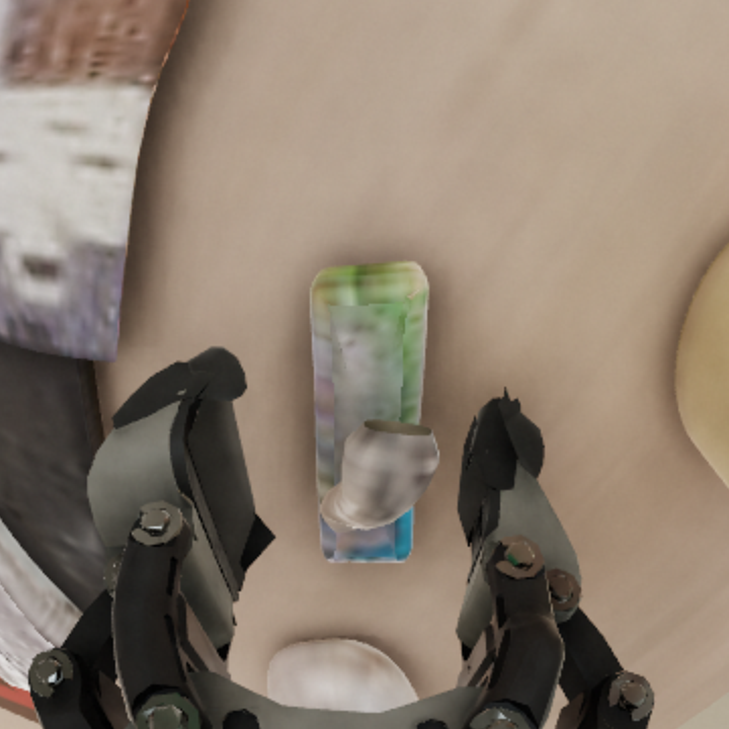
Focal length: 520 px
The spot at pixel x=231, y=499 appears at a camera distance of 109 mm.
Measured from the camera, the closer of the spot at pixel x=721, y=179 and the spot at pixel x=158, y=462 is the spot at pixel x=158, y=462.
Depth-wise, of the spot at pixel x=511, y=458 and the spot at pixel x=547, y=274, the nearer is the spot at pixel x=511, y=458.
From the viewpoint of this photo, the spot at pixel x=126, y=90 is 100 mm away.
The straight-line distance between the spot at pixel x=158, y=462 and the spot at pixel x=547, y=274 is 106 mm.
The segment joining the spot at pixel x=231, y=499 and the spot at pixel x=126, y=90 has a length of 99 mm.
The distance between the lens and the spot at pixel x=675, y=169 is 117 mm.
